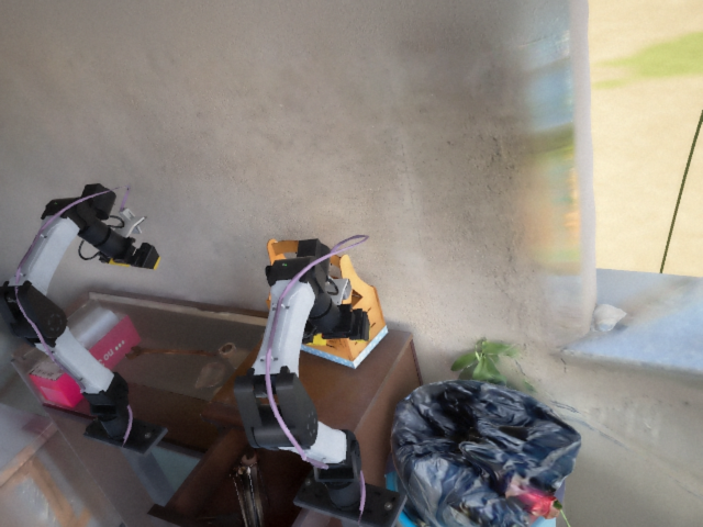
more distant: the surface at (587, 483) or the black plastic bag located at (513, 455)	The surface at (587, 483).
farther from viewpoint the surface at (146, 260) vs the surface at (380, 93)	The surface at (146, 260).
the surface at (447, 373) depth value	5.5 ft.
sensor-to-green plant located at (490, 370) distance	5.0 ft.
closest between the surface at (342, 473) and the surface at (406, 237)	The surface at (342, 473).
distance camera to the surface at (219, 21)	4.4 ft.
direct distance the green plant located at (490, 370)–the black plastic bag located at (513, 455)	0.9 ft.
